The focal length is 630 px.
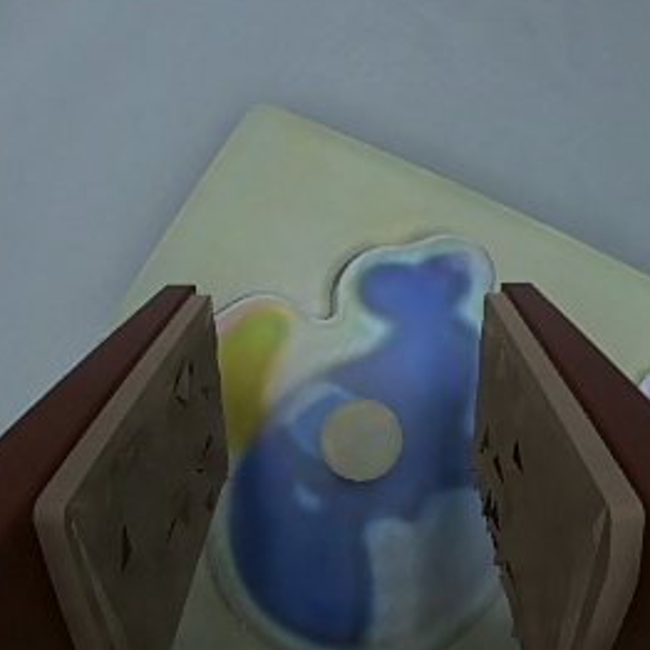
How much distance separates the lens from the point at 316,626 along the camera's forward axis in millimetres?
93

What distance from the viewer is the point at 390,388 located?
4.05 inches

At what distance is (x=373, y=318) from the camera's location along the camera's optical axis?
0.350 ft

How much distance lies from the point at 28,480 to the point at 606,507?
0.105ft

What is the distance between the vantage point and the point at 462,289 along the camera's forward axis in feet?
0.35

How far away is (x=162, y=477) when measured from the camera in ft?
0.16

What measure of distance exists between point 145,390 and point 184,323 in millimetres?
14

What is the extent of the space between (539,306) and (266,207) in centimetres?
6.7

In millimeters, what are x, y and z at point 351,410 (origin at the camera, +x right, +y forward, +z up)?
(4, 91, -12)

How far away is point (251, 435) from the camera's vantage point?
10.2cm

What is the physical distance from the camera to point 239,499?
99 millimetres

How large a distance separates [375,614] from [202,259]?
0.222 feet

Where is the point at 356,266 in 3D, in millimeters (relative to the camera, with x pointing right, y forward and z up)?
(5, 109, 10)

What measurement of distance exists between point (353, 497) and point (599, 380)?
62 mm

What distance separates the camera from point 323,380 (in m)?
0.10

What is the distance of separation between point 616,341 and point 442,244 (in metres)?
0.04

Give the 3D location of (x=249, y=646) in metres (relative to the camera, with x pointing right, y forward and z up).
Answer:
(-0.013, 0.093, -0.052)

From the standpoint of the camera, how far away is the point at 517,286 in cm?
6.4
